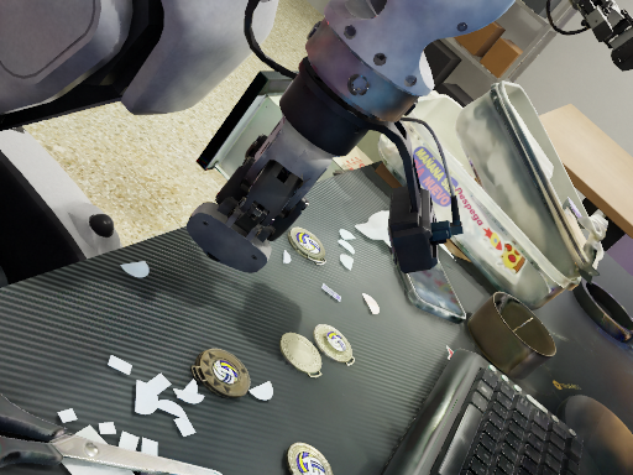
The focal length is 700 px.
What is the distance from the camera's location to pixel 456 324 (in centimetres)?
71.8

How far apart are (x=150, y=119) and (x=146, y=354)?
2063mm

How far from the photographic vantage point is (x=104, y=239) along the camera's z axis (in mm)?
1179

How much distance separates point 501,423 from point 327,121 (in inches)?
12.36

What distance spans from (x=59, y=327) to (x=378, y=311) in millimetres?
312

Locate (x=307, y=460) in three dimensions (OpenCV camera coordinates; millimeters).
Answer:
(-6, 139, 434)

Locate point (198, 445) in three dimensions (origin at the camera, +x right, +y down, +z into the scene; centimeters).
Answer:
(-6.7, 11.8, 39.5)

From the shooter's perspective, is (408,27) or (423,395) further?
(423,395)

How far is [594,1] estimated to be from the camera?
3.286 feet

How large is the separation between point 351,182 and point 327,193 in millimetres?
76

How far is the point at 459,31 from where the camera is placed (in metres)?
0.367

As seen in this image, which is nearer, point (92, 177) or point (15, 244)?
point (15, 244)

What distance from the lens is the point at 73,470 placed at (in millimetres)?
334

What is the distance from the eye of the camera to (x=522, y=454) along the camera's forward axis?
563mm

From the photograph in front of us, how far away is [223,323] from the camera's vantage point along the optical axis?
487 mm

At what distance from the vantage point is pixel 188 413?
1.337 ft

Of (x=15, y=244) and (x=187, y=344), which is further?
(x=15, y=244)
